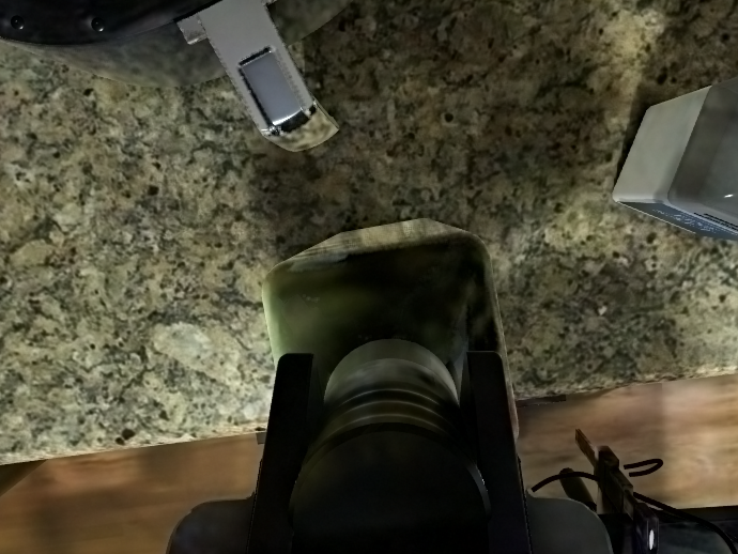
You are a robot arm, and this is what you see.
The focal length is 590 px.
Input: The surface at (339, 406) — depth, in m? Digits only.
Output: 0.104
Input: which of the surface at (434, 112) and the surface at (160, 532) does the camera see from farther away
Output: surface at (160, 532)
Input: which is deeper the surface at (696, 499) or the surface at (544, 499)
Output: surface at (696, 499)
